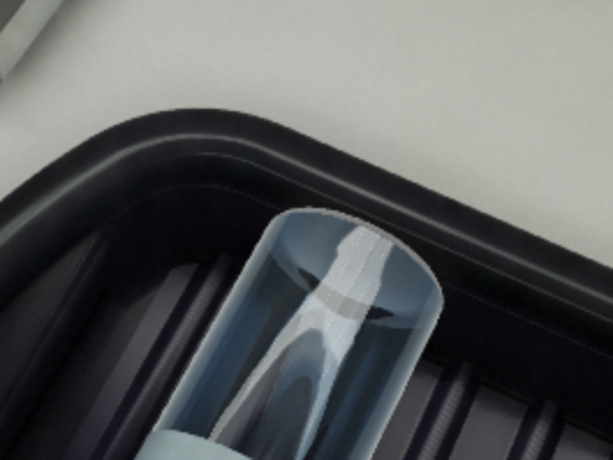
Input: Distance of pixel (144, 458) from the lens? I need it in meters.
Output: 0.202 metres
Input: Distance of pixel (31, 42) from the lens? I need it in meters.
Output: 0.271 metres
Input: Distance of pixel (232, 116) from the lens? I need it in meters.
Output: 0.236 metres
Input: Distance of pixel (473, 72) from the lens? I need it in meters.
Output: 0.281 metres
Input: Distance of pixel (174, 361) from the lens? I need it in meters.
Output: 0.238 metres
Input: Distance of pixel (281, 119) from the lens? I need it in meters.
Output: 0.271 metres
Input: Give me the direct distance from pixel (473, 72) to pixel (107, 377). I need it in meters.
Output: 0.107 metres
